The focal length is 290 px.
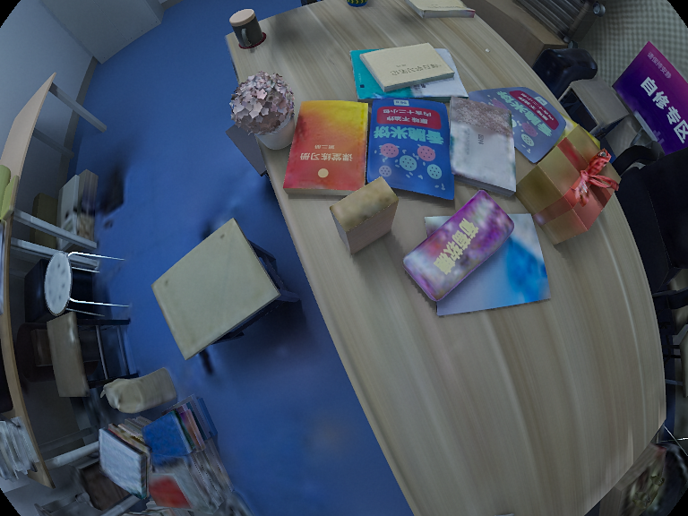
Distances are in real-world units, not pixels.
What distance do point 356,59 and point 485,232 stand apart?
524 millimetres

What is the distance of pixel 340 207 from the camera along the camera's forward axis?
1.263 feet

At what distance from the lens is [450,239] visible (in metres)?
0.473

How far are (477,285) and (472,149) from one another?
282 millimetres

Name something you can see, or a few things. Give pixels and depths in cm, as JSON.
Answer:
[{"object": "pink flowers", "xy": [265, 113], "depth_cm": 45.4}, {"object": "blue rectangular packet", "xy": [421, 145], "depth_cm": 53.1}, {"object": "small upright box", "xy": [379, 211], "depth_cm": 38.0}, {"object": "gold gift box", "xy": [580, 182], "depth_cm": 38.8}, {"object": "teal book", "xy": [434, 93], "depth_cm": 56.4}, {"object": "purple packet", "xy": [485, 228], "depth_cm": 46.4}]

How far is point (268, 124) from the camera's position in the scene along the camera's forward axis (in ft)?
1.565

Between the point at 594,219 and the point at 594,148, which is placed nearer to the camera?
the point at 594,219

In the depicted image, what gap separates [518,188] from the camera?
50.4cm

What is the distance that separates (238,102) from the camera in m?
0.451

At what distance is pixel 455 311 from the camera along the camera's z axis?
1.613 ft

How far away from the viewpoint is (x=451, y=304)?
495 mm

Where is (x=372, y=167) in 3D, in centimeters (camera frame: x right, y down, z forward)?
(5.5, -17.8, 53.7)

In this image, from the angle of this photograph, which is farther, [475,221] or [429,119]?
[429,119]

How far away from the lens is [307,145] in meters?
0.551

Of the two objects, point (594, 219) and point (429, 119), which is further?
point (429, 119)

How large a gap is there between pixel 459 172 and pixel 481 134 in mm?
119

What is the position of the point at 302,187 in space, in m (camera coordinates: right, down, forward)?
(-0.080, -0.135, 0.534)

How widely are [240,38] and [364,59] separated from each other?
15.81 inches
